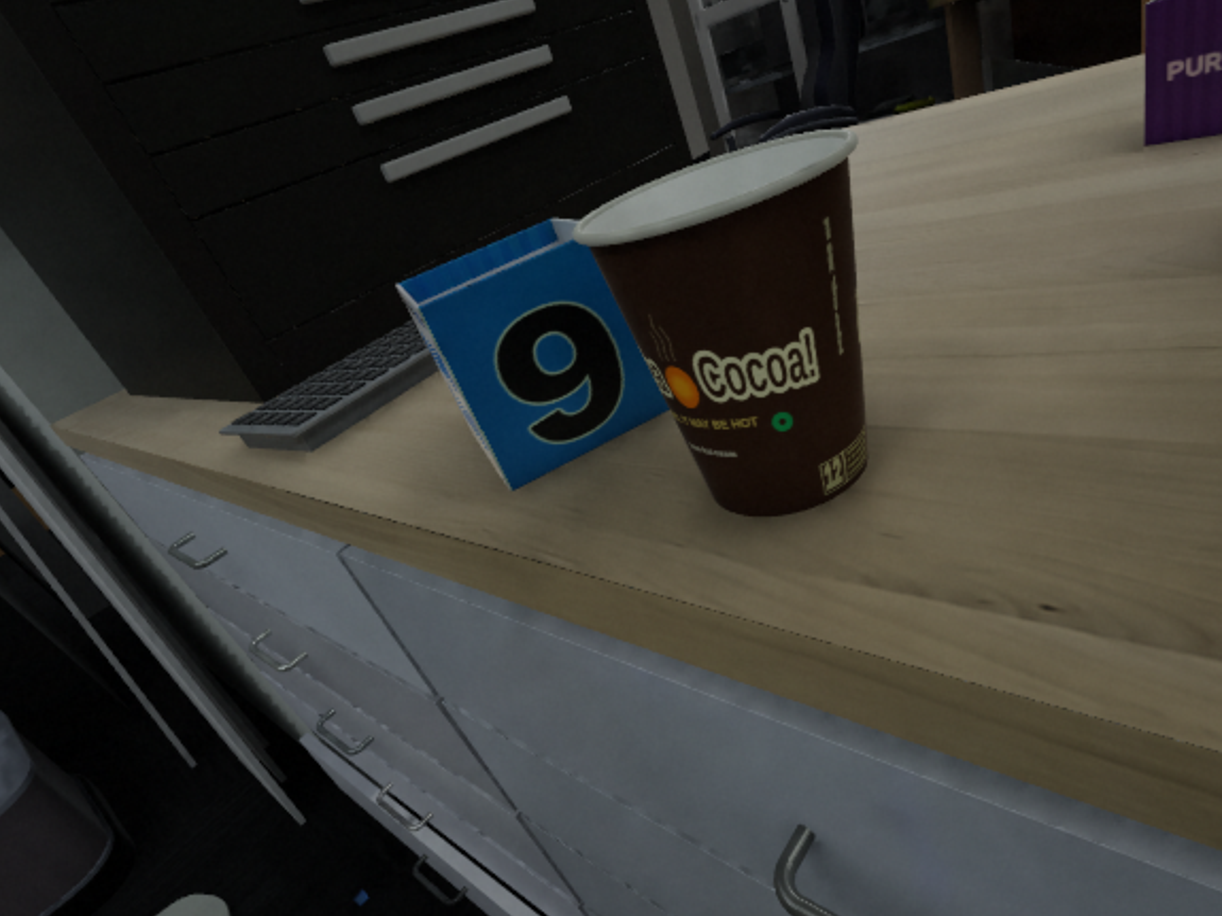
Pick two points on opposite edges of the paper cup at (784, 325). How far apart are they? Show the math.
True size ≈ 12.6 cm
Endpoints: (703, 161), (860, 476)
Size in the image = √((860 - 703)² + (476 - 161)²) = 352 px
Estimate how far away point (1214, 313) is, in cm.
26.8
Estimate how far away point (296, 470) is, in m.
0.460
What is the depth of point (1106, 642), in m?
0.165
